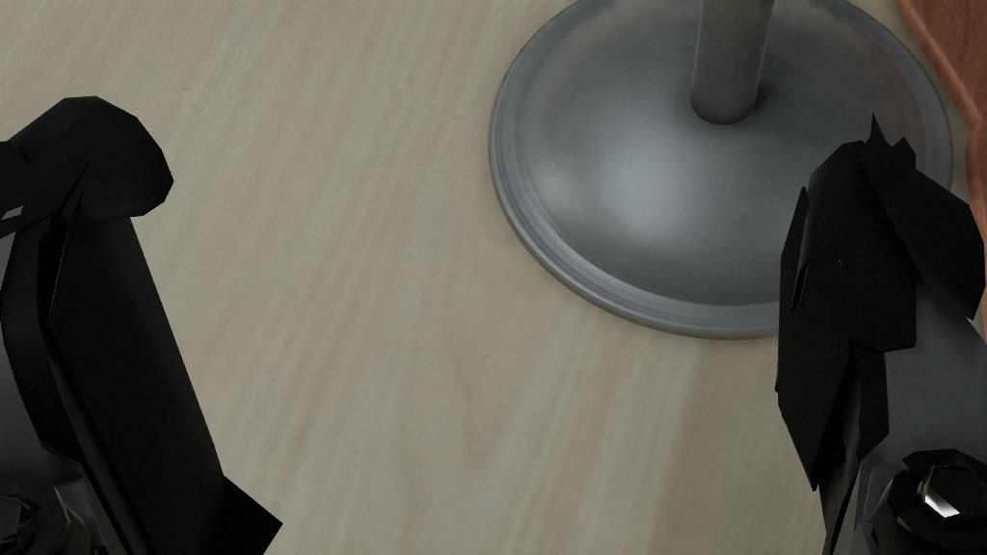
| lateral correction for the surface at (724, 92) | Right |
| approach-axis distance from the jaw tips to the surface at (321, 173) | 20.2cm |
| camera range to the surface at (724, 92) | 35.3cm |
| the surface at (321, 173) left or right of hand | Left |
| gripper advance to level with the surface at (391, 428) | 11.1cm |
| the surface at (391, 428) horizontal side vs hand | Left |
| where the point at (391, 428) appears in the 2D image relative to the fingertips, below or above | Below |
